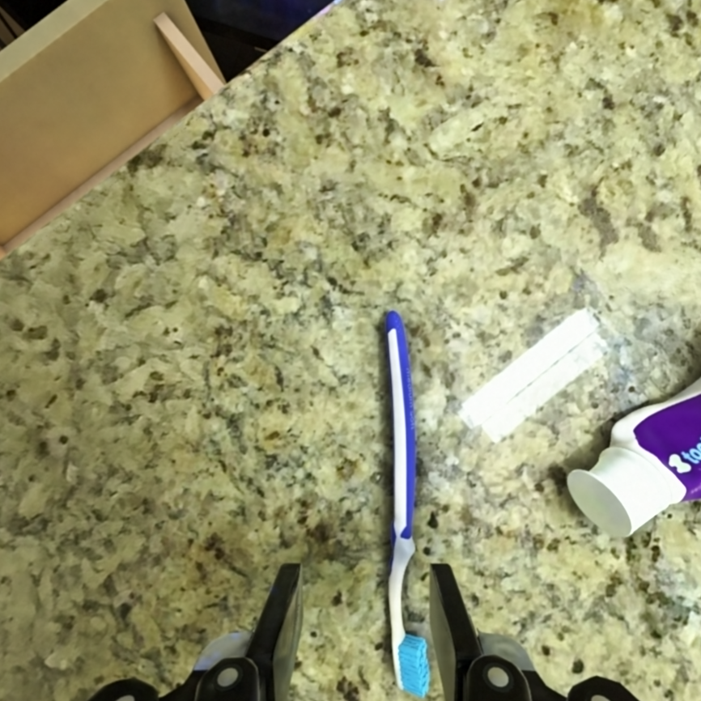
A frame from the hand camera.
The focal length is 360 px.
I'm trying to figure out if the purple toothpaste tube at (641, 470) or the point at (186, 81) is closer to the camera. Which? Return JSON. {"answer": "purple toothpaste tube at (641, 470)"}
Say the depth of the point at (227, 6). In cm, please. Return JSON. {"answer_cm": 33.7}
The point at (572, 243) and the point at (664, 476): which one is nearer to the camera? Return JSON. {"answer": "point at (664, 476)"}
Estimate how far the blue toothbrush at (409, 657) lies from the purple toothpaste tube at (641, 470) in the physical scene. In cm, please. Return JSON. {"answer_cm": 13.3}
is the blue toothbrush at (409, 657) further away than 10 cm from cam
Return JSON. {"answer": true}
From the camera, how far is the point at (228, 248)? In cm, please. Return JSON. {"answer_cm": 19.7}
